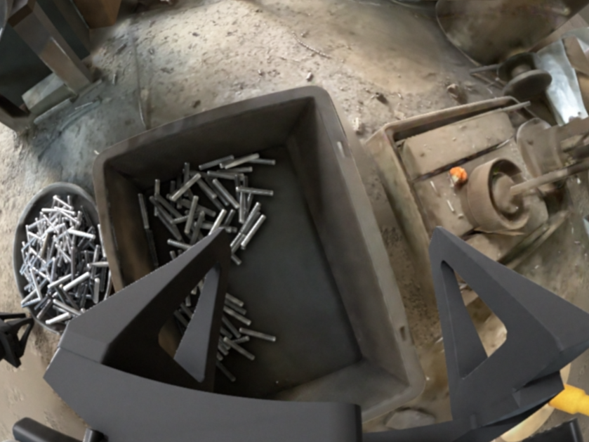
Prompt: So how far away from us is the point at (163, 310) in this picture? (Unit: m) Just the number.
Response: 0.070

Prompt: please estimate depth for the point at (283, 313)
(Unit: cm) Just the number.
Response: 39.7

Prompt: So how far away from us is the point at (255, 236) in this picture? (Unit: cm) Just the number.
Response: 40.8

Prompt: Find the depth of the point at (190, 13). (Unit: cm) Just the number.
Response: 45.5

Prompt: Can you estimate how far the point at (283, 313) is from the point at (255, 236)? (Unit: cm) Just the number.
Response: 12.0

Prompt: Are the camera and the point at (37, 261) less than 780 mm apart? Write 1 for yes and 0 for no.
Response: 1

